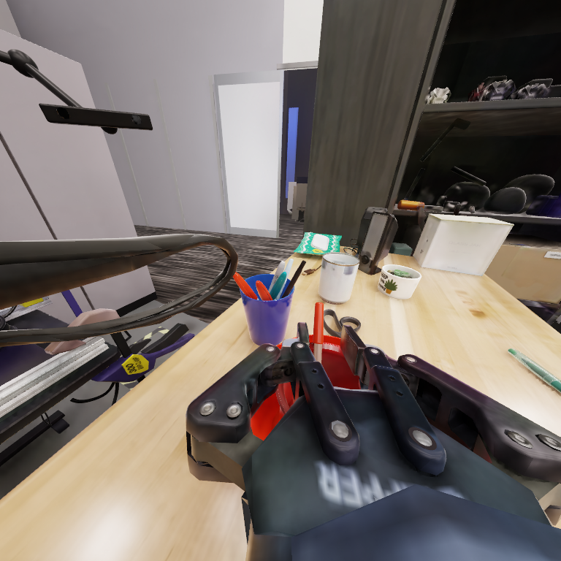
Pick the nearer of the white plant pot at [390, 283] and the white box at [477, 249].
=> The white plant pot is nearer the lens.
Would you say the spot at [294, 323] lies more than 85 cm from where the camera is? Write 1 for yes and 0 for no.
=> 0
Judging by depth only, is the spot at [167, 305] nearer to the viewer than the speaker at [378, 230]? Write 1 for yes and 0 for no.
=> 1
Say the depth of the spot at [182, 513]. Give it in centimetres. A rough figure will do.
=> The camera is 14 cm from the spot at [182, 513].
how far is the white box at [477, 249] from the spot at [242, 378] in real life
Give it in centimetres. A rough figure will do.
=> The distance is about 75 cm.
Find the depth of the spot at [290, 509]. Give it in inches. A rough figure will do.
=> 2 in from the camera.
